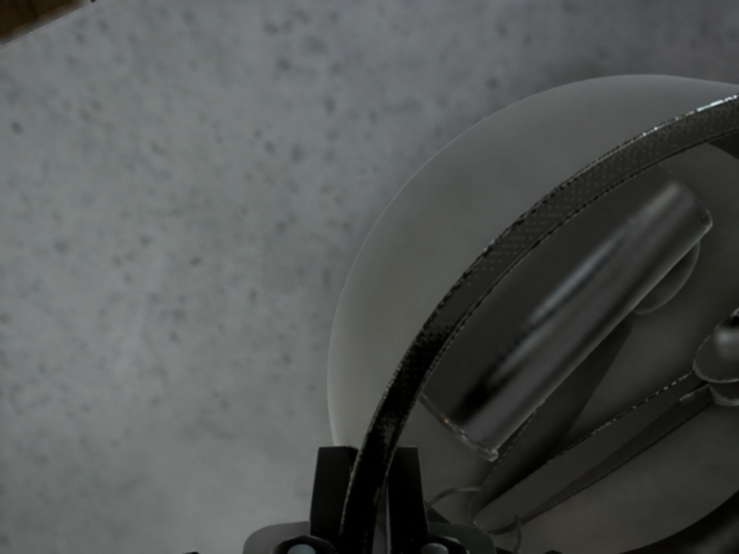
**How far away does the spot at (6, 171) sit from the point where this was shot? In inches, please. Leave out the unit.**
10.4

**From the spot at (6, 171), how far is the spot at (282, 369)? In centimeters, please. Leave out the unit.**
10.6

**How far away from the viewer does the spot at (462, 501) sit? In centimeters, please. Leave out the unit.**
26.2

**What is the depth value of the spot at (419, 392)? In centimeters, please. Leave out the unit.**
14.4

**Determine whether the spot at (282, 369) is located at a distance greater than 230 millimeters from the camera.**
yes

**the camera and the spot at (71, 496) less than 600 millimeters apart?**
yes

